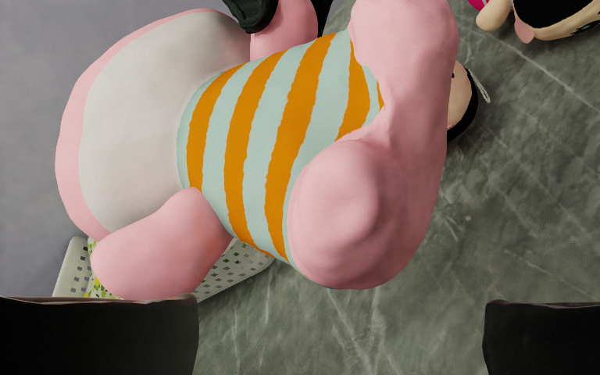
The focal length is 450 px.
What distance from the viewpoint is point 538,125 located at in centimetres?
41.3

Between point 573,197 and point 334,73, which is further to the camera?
point 573,197

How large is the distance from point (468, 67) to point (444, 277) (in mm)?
251

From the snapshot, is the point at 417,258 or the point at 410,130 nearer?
the point at 410,130

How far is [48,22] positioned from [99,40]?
0.198 ft

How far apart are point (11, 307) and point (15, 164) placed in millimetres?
667

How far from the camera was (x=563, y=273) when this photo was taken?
1.092 feet

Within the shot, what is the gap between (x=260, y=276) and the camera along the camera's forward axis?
0.524 meters

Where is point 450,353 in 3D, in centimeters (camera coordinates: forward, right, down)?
(35.0, 11.6, 12.8)

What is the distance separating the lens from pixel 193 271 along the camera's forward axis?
0.147 metres

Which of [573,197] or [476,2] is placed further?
[476,2]

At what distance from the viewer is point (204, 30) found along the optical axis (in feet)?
0.590

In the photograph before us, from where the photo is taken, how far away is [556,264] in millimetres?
339

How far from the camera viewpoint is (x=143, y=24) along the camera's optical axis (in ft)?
2.035

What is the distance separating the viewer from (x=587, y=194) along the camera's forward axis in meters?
0.354

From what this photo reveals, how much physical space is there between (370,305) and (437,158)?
29.6cm

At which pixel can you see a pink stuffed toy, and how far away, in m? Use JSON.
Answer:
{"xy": [258, 173], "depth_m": 0.137}

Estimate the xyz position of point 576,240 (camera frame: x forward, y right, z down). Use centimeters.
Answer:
(34.0, 20.8, 4.0)
